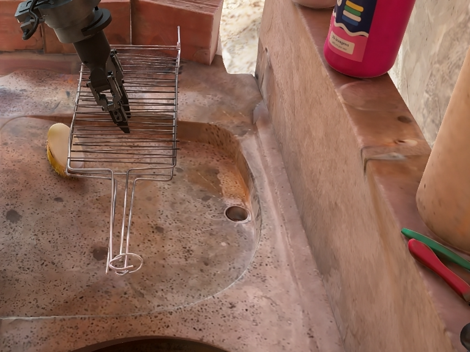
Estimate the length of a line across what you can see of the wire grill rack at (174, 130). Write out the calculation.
Physical span ≈ 16.9 cm
Edge pixels: (68, 141), (176, 154)
Apparent span = √((176 - 68)² + (154 - 141)²) = 109 px
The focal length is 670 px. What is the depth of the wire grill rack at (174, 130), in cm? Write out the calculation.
Distance from the camera = focal length × physical span / apparent span = 670 × 16.9 / 109 = 103.9 cm
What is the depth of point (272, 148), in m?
1.251
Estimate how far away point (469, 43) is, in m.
1.683
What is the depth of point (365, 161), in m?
0.820
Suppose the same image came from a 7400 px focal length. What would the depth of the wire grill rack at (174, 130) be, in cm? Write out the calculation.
Distance from the camera = focal length × physical span / apparent span = 7400 × 16.9 / 109 = 1147.3 cm
